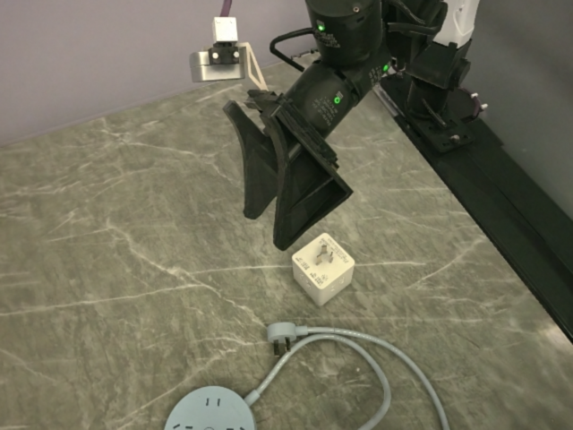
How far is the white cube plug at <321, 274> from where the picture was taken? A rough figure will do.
It's 51 cm away.

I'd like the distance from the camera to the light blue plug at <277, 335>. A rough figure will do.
Its depth is about 50 cm.

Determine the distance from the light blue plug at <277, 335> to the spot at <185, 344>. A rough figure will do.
About 12 cm apart.

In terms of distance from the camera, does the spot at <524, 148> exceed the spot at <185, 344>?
Yes

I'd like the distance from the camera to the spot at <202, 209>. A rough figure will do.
Depth: 65 cm.

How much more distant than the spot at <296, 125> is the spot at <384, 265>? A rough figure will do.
The spot at <384, 265> sits 26 cm further back.

